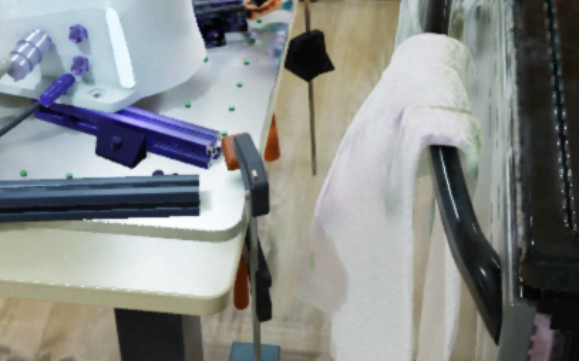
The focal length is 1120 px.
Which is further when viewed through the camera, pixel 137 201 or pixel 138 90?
pixel 138 90

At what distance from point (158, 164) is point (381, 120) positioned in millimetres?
191

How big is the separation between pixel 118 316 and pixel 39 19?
0.268 m

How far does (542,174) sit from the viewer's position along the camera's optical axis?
0.724 metres

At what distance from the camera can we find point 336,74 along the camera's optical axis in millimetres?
2512

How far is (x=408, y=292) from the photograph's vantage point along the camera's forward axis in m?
0.920

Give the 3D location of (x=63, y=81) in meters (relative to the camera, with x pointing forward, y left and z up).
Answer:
(0.960, 0.195, 0.086)

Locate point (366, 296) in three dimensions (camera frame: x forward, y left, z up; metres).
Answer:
(1.018, -0.069, -0.105)

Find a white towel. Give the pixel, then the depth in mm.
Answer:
(356, 255), 1013 mm

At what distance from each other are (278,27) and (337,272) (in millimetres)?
261

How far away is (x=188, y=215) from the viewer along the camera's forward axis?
2.933 feet

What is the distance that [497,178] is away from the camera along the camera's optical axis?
2.783ft

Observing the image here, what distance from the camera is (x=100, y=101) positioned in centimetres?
96.4

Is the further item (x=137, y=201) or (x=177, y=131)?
(x=177, y=131)

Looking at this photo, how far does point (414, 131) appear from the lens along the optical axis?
882mm

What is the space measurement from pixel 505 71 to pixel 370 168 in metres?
0.138

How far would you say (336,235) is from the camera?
102.9 cm
